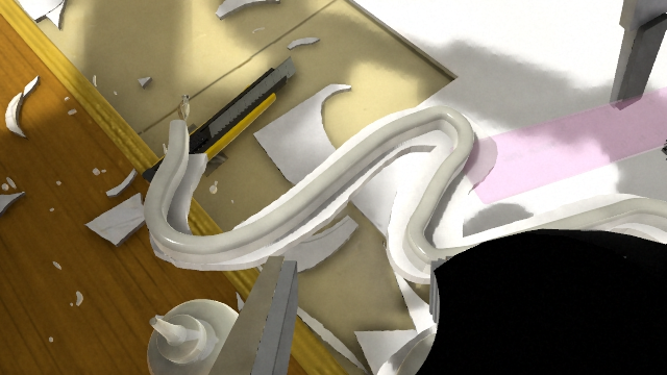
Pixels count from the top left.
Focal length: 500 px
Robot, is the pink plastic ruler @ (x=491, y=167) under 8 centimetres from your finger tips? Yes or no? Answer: No
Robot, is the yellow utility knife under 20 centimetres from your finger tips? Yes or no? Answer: No
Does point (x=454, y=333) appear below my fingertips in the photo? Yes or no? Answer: Yes
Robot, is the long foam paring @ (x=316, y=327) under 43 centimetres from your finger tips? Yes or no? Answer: Yes
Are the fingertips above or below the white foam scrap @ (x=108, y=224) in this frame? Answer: Below
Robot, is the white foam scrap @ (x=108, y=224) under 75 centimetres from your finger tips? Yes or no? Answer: Yes
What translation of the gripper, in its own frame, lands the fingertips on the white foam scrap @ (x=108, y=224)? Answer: Left 18.6 centimetres, down 6.3 centimetres, forward 27.6 centimetres
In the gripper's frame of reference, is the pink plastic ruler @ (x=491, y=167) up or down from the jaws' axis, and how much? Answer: Up 1.3 centimetres
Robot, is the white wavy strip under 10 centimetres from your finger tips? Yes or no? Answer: Yes
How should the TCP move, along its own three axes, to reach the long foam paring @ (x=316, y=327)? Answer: Left 1.9 centimetres, down 12.0 centimetres, forward 21.3 centimetres
